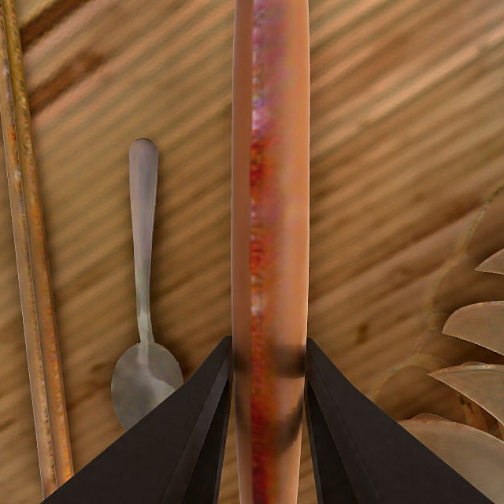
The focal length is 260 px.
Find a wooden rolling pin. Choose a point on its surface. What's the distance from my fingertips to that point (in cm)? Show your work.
Where the fingertips would meet: at (267, 349), depth ≈ 10.5 cm
Wooden rolling pin: at (285, 31), depth ≈ 7.4 cm
Ahead = object depth - fingertip depth = 7.4 - 10.5 = -3.1 cm
Right of the fingertips ≈ 0.4 cm
Down from the fingertips ≈ -10.0 cm
Total distance = sqrt(ahead^2 + right^2 + down^2) = sqrt((-3.1)^2 + 0.4^2 + (-10.0)^2) = 10.5 cm
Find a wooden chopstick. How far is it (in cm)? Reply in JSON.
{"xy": [24, 116], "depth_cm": 11.3}
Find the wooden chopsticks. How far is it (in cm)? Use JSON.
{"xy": [41, 400], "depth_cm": 12.6}
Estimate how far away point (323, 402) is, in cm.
7.0
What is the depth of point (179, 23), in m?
0.11
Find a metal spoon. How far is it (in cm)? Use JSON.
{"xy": [161, 372], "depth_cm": 12.6}
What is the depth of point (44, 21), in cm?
11.0
